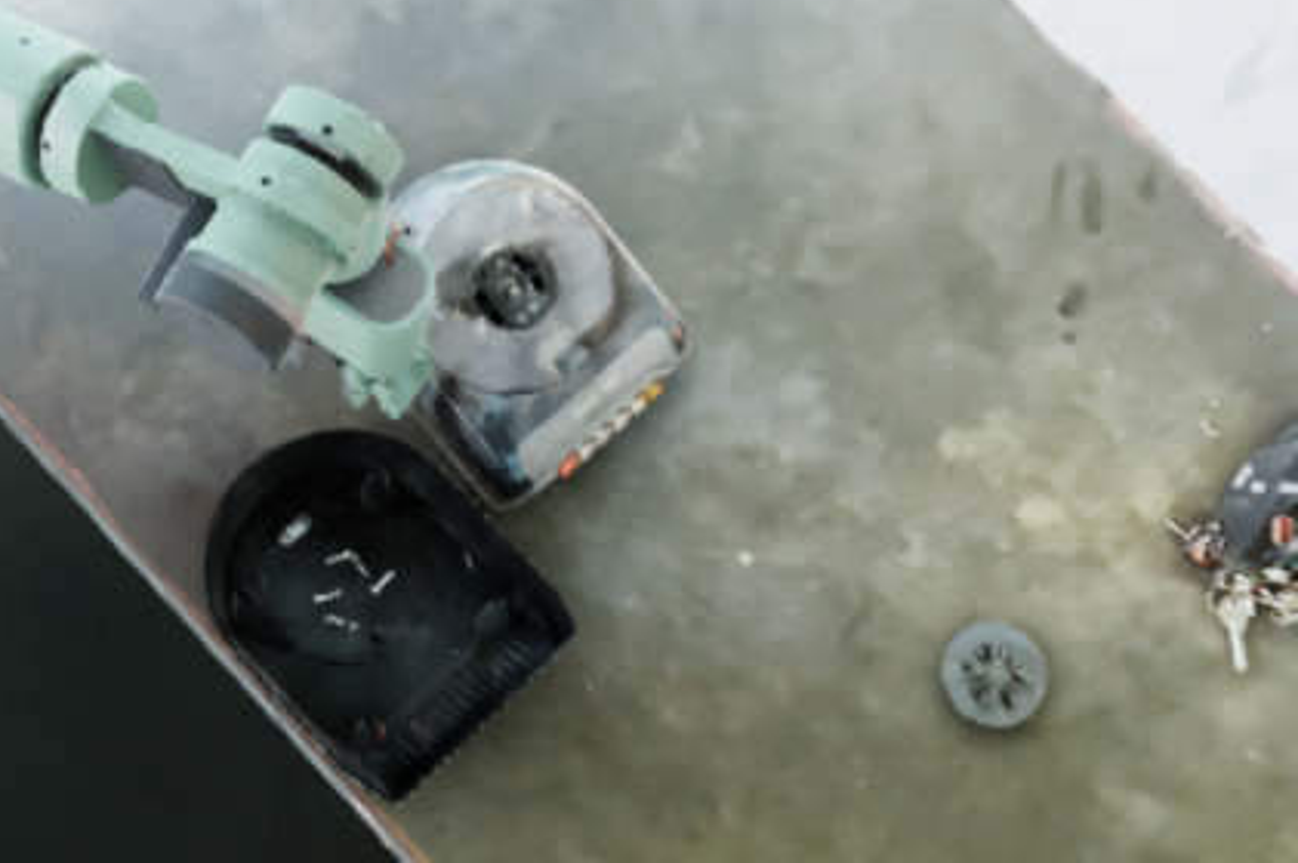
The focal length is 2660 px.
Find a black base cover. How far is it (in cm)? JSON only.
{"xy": [473, 642], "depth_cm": 145.5}
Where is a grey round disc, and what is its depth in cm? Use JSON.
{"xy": [988, 664], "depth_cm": 146.7}
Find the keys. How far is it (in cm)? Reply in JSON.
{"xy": [1268, 494], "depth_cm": 148.6}
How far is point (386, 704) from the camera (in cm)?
144.8
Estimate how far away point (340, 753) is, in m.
1.423
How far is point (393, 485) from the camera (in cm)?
147.7
